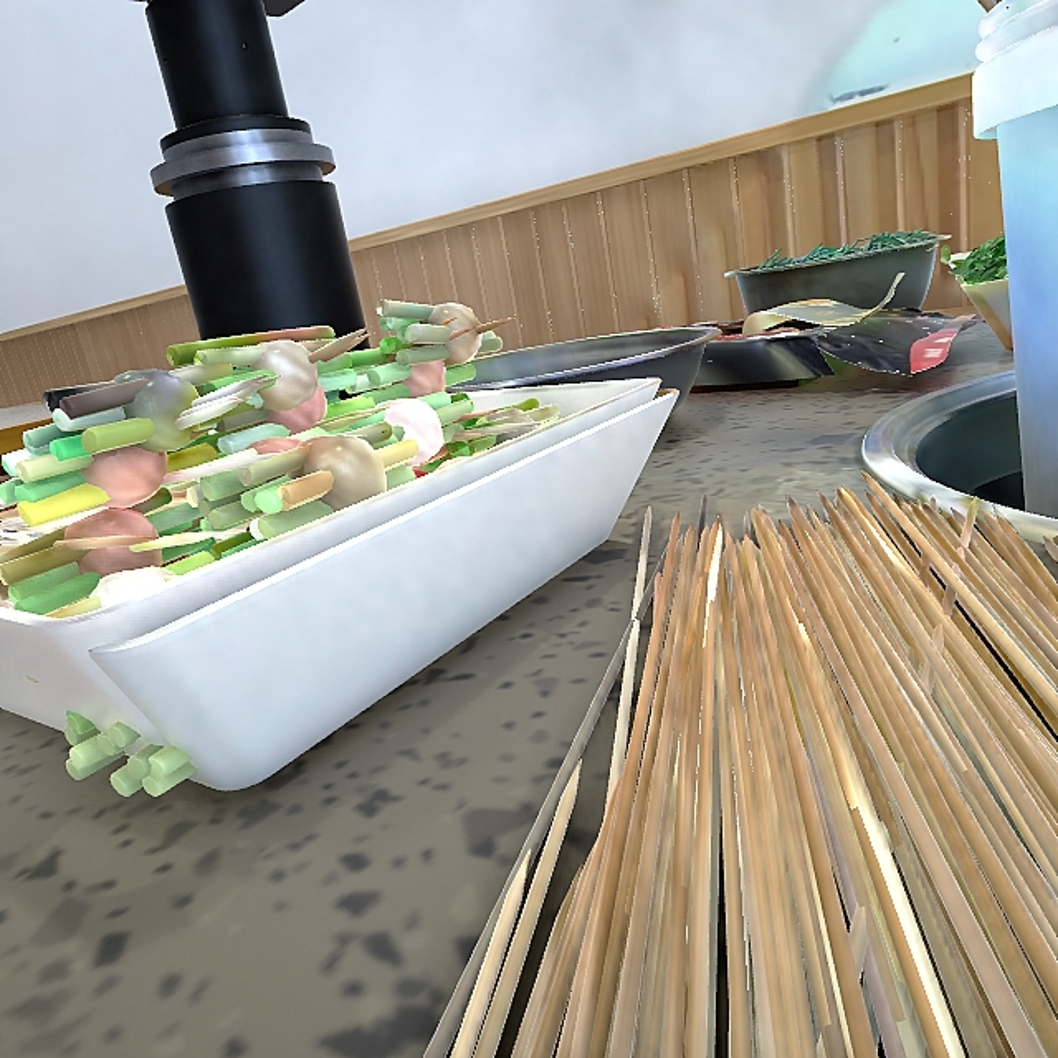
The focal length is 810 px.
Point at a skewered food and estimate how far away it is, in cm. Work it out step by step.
Position in the image: (123, 402)
Opposite edges: (133, 370), (141, 447)
Span in pixels = sqrt((141 - 133)^2 + (447 - 370)^2) = 77 px
Physical span: about 2.0 cm
Depth = focal length * physical span / span in pixels = 810 * 2.0 / 77 = 21.0 cm
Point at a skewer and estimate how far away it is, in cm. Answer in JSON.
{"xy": [1004, 830], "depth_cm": 12.3}
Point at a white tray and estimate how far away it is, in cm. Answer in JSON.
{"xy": [268, 670], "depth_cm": 17.6}
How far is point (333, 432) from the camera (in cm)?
24.9
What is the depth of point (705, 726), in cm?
16.6
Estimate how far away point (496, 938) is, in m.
0.132
